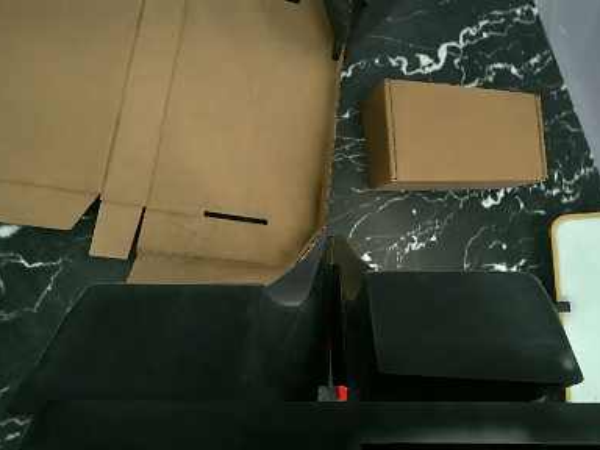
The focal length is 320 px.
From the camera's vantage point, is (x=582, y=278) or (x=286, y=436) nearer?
(x=286, y=436)

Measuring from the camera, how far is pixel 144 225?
0.811 feet

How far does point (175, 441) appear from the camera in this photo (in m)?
0.028

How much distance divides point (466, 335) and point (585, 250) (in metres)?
0.416

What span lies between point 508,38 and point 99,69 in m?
0.445

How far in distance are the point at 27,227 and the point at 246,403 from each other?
1.014 ft

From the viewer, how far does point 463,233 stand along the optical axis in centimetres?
34.1

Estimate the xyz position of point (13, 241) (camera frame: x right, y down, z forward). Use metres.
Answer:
(-0.212, 0.012, 0.263)

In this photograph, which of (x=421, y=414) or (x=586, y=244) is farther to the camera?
(x=586, y=244)

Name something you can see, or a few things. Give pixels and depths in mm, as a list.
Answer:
- small closed cardboard box (494,138): 295 mm

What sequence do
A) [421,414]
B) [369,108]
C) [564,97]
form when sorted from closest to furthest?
1. [421,414]
2. [369,108]
3. [564,97]

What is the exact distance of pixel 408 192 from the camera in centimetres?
33.1

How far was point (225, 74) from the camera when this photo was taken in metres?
0.266

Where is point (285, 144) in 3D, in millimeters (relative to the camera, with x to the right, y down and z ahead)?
(-11, -66, 263)

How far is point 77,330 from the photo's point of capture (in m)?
0.036

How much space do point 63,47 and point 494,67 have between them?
0.432 meters

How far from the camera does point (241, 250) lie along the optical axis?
0.255 metres

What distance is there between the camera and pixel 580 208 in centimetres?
37.9
